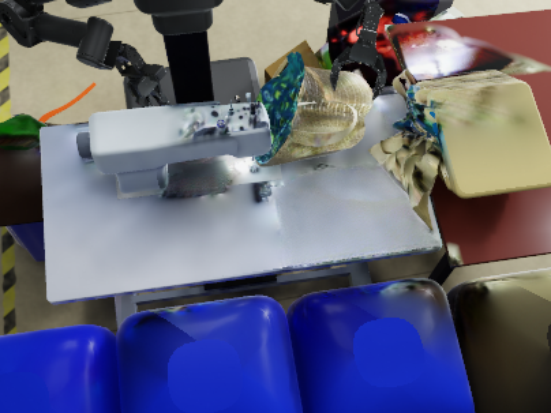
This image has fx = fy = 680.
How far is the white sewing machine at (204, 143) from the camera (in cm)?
190.8
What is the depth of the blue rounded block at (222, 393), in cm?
186.1
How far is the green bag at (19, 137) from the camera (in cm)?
240.0
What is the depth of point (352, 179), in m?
2.169
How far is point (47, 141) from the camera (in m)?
2.156
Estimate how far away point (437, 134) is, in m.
2.047
